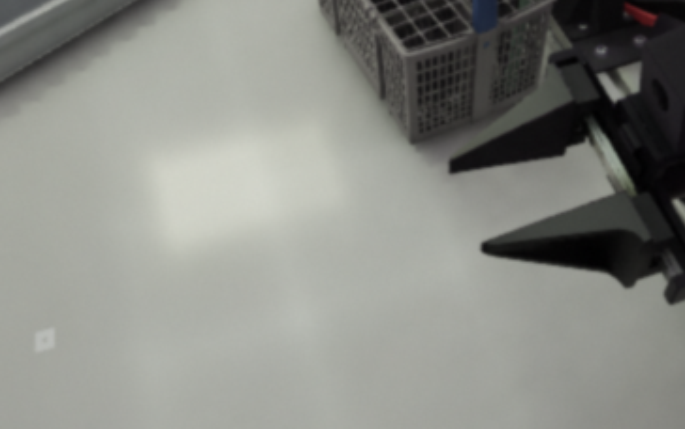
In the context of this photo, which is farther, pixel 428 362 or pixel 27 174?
pixel 27 174

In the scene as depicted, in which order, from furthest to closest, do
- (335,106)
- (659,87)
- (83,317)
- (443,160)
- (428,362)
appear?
(335,106) → (443,160) → (83,317) → (428,362) → (659,87)

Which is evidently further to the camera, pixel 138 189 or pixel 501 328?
pixel 138 189

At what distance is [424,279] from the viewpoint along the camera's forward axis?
64.2 cm

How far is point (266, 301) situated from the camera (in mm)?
647

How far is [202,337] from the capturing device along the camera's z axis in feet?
2.088

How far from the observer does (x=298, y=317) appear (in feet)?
2.089

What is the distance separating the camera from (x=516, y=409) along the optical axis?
0.574 m

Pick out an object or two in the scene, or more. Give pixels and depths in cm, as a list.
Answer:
- grey cutlery basket (394, 49): 64.9 cm

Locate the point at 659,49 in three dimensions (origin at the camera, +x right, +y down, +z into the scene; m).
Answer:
(0.156, -0.081, 0.367)

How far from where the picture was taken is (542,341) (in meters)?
0.600

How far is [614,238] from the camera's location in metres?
0.388

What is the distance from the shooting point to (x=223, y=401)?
1.986 ft

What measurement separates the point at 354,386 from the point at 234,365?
9.4 cm

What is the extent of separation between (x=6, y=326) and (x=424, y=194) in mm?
348

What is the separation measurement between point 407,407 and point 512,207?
198 millimetres

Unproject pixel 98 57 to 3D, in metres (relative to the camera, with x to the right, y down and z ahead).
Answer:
(-0.239, -0.157, 0.821)

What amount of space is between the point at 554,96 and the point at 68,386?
1.394 ft
